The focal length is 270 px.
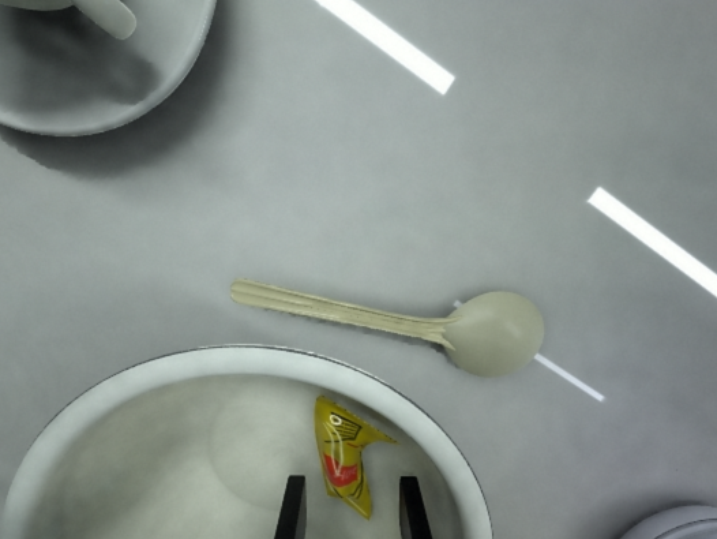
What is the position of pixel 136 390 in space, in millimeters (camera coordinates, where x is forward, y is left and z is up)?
(74, 61, -33)

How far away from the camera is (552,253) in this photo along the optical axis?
13.1 cm

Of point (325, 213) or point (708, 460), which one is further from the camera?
point (708, 460)

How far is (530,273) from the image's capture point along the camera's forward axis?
13.2 centimetres

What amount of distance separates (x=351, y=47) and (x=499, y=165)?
0.262 ft

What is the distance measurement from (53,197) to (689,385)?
31.2 centimetres

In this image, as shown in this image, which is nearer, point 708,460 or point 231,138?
point 231,138

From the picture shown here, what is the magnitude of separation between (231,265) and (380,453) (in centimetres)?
11.7

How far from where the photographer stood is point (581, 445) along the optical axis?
0.496ft

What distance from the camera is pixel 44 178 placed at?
10.9cm

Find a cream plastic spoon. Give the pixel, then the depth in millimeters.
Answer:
(485, 330), 124 millimeters

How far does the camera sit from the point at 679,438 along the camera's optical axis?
154 millimetres

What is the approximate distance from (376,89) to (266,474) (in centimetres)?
18.8

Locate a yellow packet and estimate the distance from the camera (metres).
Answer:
(334, 429), 0.124 metres

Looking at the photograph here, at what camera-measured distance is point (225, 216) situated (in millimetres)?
118

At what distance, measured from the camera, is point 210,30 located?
0.342 feet

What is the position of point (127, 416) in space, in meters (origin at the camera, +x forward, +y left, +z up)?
(0.095, 0.083, -0.052)

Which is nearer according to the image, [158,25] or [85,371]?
[158,25]

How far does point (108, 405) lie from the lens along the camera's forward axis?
74 mm
